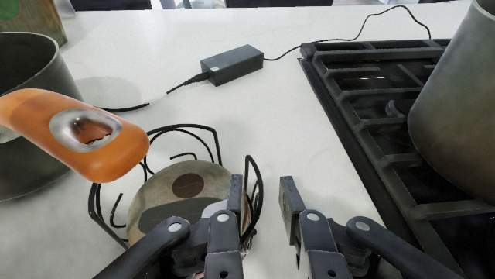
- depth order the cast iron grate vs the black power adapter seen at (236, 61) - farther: The black power adapter.
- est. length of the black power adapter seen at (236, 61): 10.9 centimetres.
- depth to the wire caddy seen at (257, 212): 13.6 centimetres.
